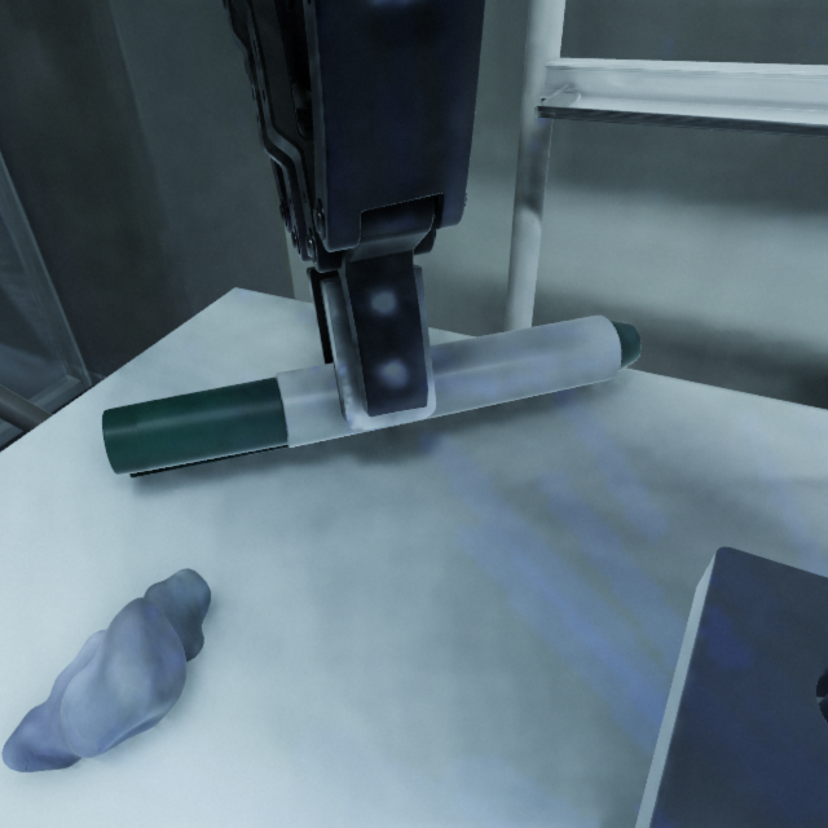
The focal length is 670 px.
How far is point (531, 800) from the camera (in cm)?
10.6
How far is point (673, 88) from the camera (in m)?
0.56
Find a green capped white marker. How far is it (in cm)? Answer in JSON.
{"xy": [550, 346], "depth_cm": 17.0}
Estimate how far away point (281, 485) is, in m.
0.17
